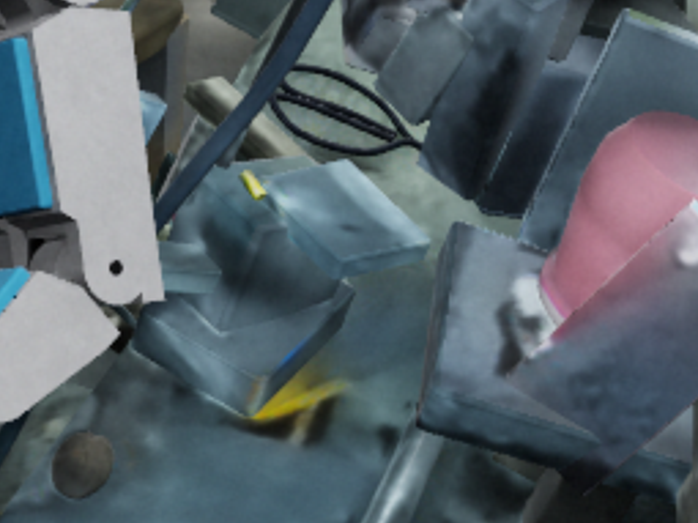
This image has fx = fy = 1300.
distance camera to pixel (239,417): 646 mm.
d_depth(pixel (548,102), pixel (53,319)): 261 mm.
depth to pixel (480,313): 474 mm.
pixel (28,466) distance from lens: 602 mm.
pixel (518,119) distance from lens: 510 mm.
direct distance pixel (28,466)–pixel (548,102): 279 mm.
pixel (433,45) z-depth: 493 mm.
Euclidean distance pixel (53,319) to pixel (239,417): 404 mm.
